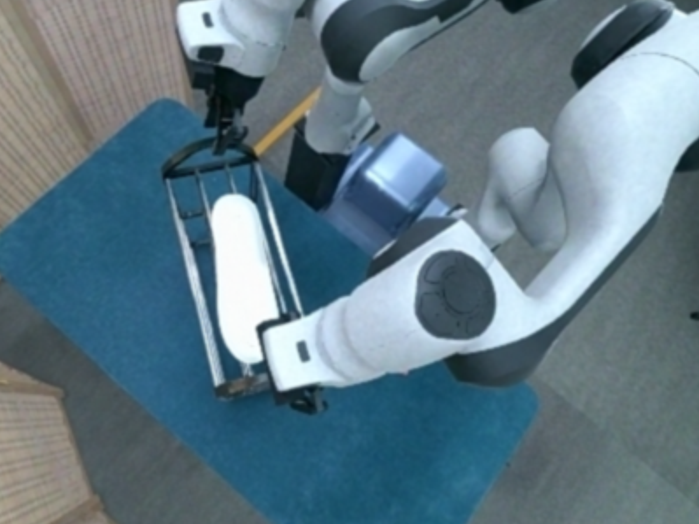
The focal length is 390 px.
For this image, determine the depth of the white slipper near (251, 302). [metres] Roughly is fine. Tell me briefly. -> Maybe 0.62 m.
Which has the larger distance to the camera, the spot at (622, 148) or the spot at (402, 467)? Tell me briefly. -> The spot at (402, 467) is the farther one.
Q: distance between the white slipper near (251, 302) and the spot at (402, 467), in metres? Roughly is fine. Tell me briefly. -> The distance is about 0.63 m.
